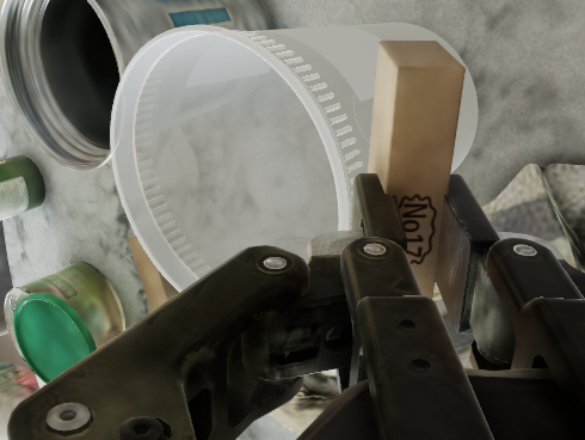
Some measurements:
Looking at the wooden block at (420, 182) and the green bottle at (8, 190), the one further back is the green bottle.
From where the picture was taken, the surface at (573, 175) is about 308mm away.
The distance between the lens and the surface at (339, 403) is 96mm.
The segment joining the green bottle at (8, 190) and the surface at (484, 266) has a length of 513mm.
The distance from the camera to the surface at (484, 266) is 134mm.
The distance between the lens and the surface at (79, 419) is 84mm.
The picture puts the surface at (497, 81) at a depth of 323mm.
